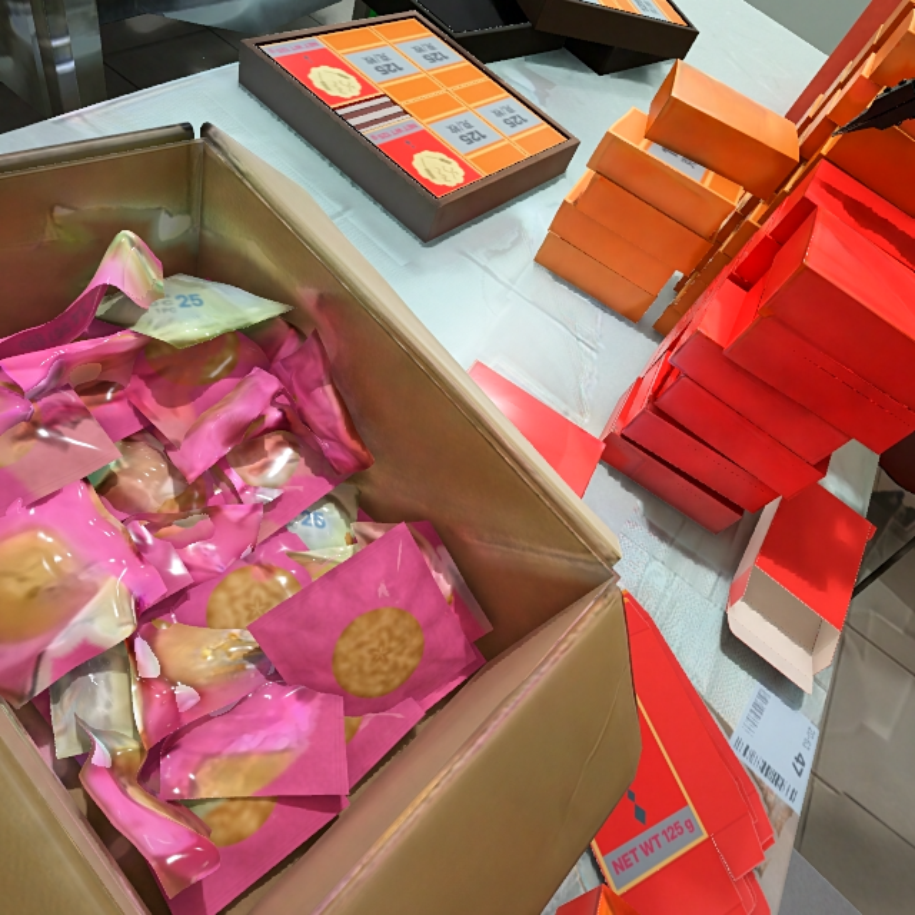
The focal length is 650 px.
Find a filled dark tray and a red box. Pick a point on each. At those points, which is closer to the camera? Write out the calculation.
Filled dark tray: at (559, 20), depth ≈ 107.3 cm
Red box: at (794, 369), depth ≈ 51.3 cm
Compare the depths: 51.3 < 107.3
Answer: red box
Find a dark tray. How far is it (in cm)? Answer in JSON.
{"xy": [465, 203], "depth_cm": 77.4}
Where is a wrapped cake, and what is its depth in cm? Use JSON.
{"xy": [66, 575], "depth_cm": 37.9}
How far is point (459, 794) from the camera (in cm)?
28.1
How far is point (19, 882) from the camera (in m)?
0.218
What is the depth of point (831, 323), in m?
0.478
